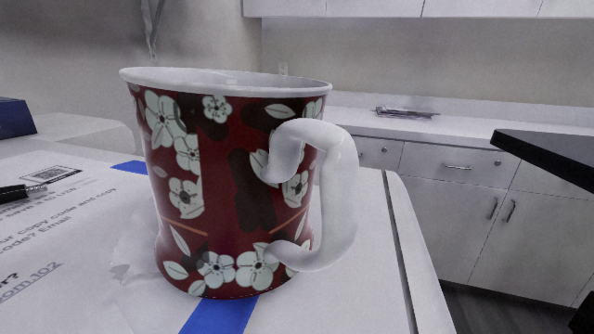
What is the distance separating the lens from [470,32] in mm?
1342

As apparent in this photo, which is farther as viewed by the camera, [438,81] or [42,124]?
[438,81]

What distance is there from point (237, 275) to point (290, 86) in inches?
4.23

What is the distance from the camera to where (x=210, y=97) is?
0.242 feet

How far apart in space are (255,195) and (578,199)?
147.3 cm

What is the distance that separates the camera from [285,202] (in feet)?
0.337

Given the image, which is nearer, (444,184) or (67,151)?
(67,151)

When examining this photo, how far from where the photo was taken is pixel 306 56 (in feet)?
5.242

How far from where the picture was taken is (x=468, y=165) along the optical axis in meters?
1.039

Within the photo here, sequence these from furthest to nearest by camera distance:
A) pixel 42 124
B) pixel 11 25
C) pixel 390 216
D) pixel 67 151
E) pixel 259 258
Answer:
pixel 11 25
pixel 42 124
pixel 67 151
pixel 390 216
pixel 259 258

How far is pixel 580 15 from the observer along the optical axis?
3.216 feet

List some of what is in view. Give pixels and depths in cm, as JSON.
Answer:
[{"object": "drawer", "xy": [420, 155], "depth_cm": 107.3}, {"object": "pen", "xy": [16, 191], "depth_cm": 16.3}, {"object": "cabinet door", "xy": [539, 248], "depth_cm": 109.0}]

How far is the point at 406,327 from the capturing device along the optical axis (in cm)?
10.2

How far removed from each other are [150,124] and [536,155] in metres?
0.287

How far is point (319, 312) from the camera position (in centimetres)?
10.6

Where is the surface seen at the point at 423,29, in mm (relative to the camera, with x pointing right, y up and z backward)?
(732, 796, -1388)

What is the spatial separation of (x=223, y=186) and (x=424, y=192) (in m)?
1.220

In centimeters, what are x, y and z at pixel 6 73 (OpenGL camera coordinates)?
(-58.6, 18.8, -48.5)
